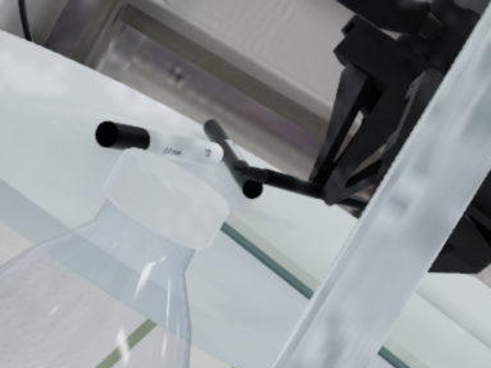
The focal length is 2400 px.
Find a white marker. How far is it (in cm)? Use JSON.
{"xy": [216, 154], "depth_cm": 149.8}
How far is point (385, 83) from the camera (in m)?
1.456
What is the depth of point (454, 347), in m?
1.361
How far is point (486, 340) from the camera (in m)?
1.425
